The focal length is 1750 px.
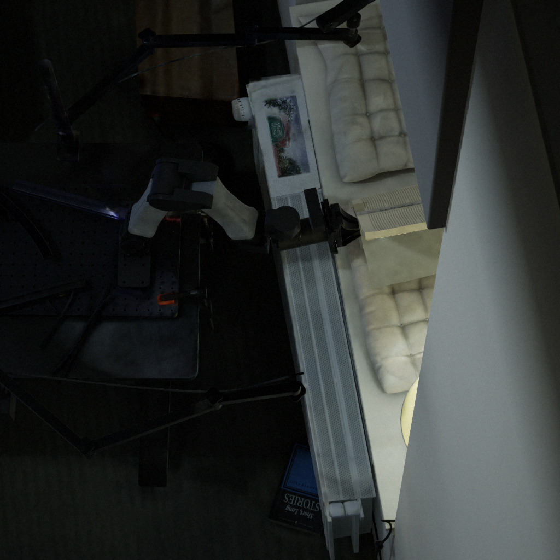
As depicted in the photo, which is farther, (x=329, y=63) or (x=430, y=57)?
(x=329, y=63)

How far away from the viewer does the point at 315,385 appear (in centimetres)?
391.9

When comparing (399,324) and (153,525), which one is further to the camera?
(153,525)

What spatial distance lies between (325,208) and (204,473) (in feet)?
3.52

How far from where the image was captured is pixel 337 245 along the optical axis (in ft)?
11.97

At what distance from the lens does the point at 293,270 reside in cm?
401.7

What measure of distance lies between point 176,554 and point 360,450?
2.347ft

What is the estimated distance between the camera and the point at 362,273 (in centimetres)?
372.8

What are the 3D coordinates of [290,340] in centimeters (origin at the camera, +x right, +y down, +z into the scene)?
(2.6, 15.1, 434.9)

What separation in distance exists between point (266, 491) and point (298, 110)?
0.96m

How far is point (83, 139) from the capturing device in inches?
187.07

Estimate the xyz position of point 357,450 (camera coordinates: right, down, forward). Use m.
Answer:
(0.172, 0.377, 3.863)

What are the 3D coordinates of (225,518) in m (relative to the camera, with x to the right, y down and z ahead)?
(-0.136, 0.595, 4.371)

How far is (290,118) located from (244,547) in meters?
1.07

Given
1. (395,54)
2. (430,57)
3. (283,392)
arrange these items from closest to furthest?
(430,57) → (395,54) → (283,392)

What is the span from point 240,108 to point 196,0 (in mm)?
647

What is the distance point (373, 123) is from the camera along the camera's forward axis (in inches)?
151.74

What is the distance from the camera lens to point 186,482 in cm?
440.7

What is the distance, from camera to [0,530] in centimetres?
438.0

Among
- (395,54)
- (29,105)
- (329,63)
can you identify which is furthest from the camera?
(29,105)

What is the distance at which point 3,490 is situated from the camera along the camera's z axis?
4.42m

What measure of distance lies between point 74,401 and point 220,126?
853mm

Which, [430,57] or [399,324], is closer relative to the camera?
[430,57]
